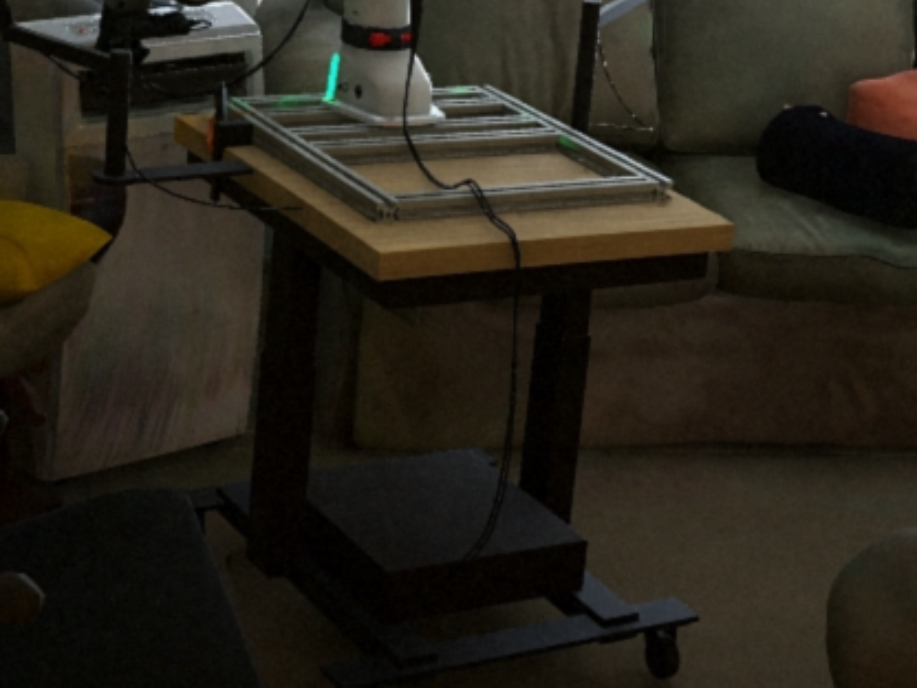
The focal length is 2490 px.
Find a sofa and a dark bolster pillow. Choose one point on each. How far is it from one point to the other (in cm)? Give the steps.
Sofa: at (834, 391), depth ≈ 500.9 cm
Dark bolster pillow: at (893, 175), depth ≈ 501.4 cm
Gap in the image plane ≈ 45.1 cm
Depth gap = 501.4 - 500.9 = 0.5 cm
Total distance = √(gap in the image plane² + depth gap²) = √(45.1² + 0.5²) = 45.1 cm
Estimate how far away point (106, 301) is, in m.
4.453
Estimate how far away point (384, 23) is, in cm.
409.9
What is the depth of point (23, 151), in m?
4.384
